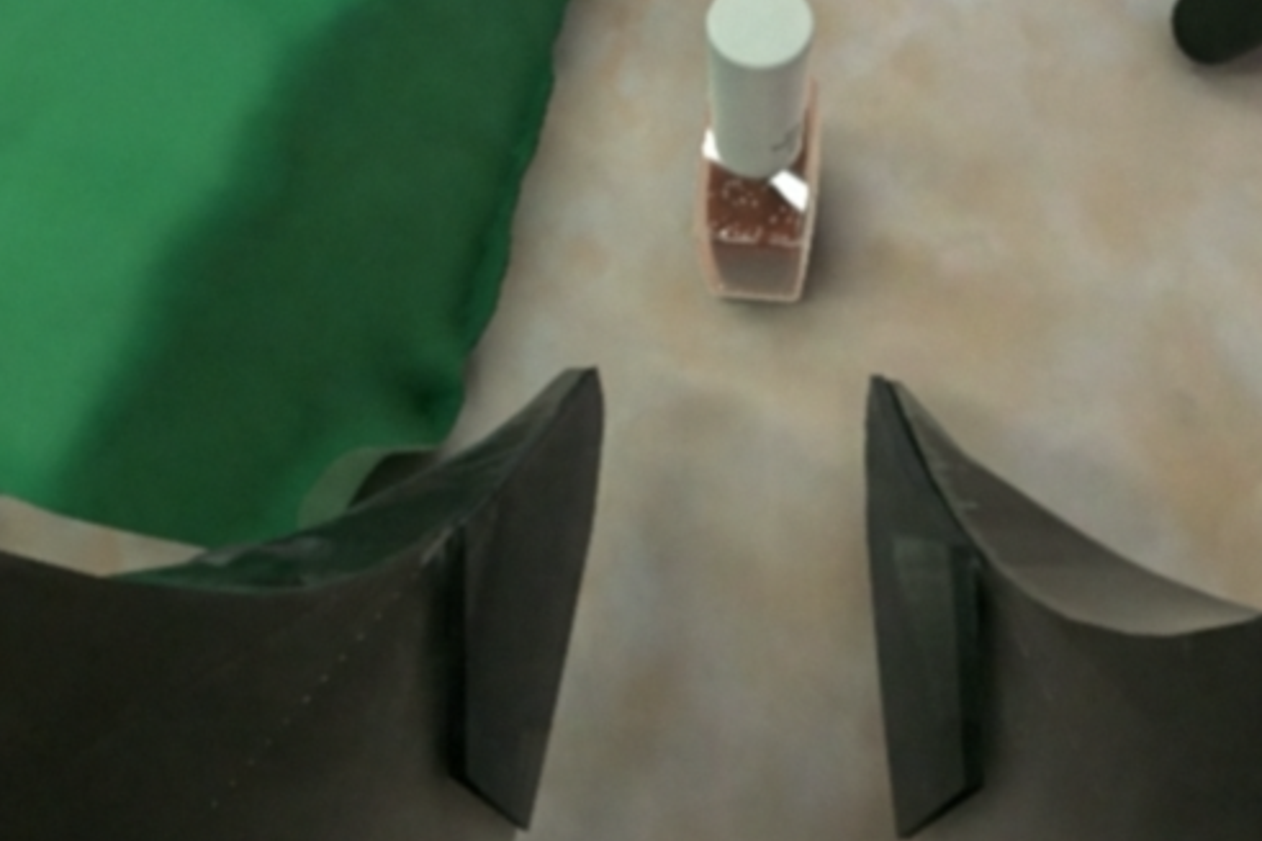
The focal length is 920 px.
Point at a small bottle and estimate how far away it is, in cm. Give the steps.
Location: (754, 237)
Edge pixels: (696, 179), (817, 188)
Size in pixels = √((817 − 696)² + (188 − 179)²) = 121 px
True size ≈ 2.1 cm
Depth = focal length × true size / size in pixels = 920 × 2.1 / 121 = 16.0 cm
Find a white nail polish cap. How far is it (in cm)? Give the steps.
Location: (746, 86)
Edge pixels: (710, 78), (808, 78)
Size in pixels = 808 − 710 = 98 px
True size ≈ 1.5 cm
Depth = focal length × true size / size in pixels = 920 × 1.5 / 98 = 14.1 cm
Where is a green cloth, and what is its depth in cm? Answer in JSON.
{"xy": [47, 304], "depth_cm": 11.6}
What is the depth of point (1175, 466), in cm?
17.5
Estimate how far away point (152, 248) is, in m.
0.119
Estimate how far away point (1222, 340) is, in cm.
18.3
